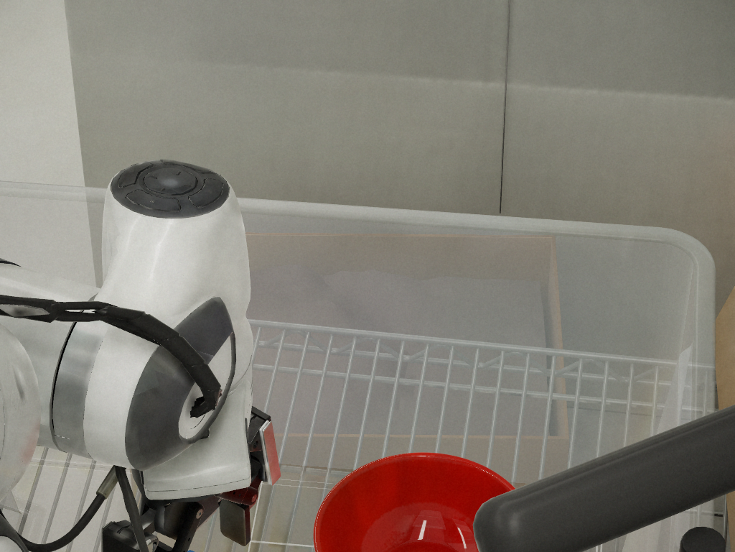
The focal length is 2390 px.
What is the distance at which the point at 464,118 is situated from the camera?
8.471 feet

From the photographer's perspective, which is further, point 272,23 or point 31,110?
point 31,110

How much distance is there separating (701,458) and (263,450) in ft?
2.29

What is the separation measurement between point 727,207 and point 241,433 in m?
1.28

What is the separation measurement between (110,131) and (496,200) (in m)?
0.44

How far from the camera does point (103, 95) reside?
2.64m

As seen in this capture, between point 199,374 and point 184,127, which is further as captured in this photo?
point 184,127

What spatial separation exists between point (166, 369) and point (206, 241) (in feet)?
0.27

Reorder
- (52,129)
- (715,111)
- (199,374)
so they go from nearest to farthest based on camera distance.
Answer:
(199,374)
(715,111)
(52,129)

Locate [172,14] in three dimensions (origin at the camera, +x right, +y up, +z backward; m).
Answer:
(-0.207, 0.278, -2.545)

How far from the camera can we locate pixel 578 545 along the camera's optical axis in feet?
2.93

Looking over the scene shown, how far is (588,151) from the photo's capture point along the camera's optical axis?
258.8 cm

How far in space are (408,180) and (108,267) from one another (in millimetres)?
1284

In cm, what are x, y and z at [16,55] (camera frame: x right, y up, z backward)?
(-49.5, 31.0, -337.2)

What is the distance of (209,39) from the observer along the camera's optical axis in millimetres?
2561

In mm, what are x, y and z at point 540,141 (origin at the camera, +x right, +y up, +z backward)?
(188, 145, -2588)

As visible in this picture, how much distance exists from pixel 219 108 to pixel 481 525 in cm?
176.6

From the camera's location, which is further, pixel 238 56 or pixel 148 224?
pixel 238 56

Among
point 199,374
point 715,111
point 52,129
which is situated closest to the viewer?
point 199,374

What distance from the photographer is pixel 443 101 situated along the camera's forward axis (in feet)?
8.43

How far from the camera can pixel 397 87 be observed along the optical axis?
2.57 metres

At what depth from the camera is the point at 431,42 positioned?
8.263 ft

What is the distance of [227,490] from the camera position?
1424 millimetres
